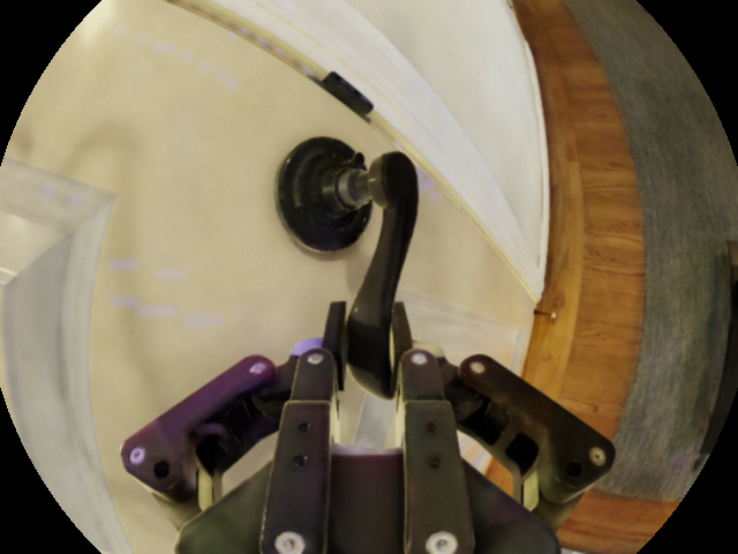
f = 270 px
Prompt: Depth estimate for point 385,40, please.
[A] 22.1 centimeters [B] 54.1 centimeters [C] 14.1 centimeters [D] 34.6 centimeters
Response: C

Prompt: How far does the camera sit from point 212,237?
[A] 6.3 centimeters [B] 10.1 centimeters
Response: B

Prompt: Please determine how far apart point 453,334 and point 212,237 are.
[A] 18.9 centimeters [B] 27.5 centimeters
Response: B

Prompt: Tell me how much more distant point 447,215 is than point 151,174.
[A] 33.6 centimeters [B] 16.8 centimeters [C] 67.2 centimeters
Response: B

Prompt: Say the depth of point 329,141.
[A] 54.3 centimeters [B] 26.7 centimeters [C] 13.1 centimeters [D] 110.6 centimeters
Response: C

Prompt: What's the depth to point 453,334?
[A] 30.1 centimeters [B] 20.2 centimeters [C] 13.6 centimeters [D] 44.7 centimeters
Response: A

